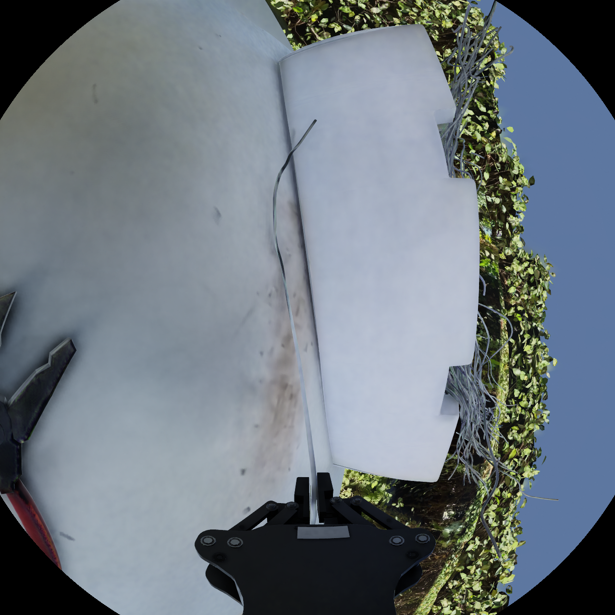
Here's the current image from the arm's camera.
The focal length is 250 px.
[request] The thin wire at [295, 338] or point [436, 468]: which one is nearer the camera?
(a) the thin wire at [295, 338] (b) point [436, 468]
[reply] (a) the thin wire at [295, 338]
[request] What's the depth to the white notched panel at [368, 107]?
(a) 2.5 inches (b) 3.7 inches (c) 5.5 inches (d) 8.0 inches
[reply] (d) 8.0 inches
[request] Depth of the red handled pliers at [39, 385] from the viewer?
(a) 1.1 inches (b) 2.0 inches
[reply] (b) 2.0 inches
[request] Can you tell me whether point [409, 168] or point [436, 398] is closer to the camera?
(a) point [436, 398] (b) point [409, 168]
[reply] (b) point [409, 168]
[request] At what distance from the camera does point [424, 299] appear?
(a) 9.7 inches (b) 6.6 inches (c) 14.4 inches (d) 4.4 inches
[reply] (a) 9.7 inches
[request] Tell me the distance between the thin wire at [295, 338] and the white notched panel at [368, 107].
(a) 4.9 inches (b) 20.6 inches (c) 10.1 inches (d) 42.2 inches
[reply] (c) 10.1 inches
